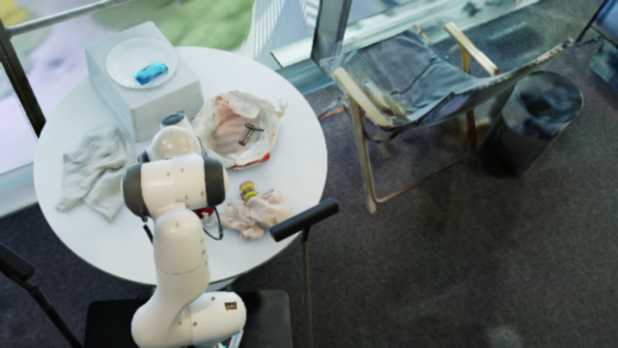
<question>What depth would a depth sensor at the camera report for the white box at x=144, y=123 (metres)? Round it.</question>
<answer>1.9 m</answer>
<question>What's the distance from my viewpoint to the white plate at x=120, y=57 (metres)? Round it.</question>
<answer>1.9 m</answer>
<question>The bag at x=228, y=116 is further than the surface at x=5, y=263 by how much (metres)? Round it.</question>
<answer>0.9 m</answer>
